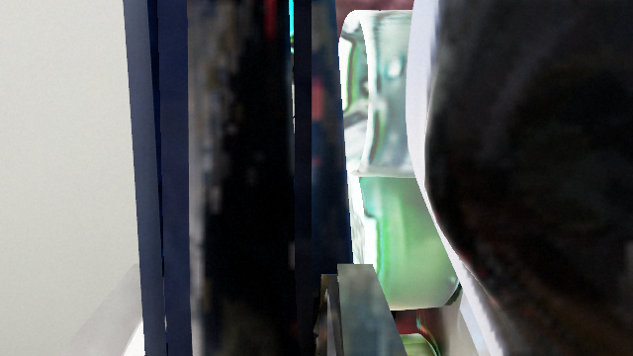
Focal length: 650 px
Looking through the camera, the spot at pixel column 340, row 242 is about 5.4 inches away.
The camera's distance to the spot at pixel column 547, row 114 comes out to 3.9 inches.
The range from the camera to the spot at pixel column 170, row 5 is 1.5 inches.
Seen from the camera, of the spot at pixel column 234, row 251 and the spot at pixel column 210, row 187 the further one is the spot at pixel column 234, row 251.
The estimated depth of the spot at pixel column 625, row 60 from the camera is 3.4 inches.
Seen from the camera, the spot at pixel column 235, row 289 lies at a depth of 4.1 inches.
